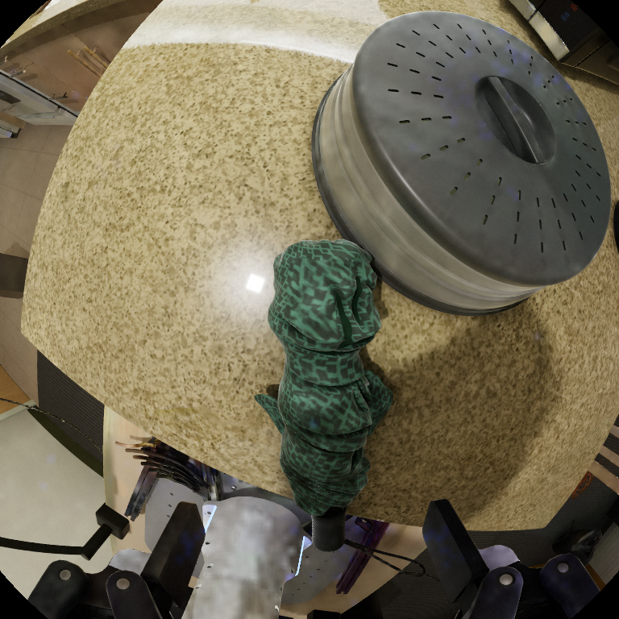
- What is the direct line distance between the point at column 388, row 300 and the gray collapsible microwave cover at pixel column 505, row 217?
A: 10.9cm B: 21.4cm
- A
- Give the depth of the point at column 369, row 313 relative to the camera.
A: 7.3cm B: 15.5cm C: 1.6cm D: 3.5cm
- B
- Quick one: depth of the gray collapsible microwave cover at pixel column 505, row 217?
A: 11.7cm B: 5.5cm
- A
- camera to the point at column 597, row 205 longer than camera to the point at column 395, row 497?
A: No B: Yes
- A
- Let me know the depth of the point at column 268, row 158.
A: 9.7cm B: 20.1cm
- B
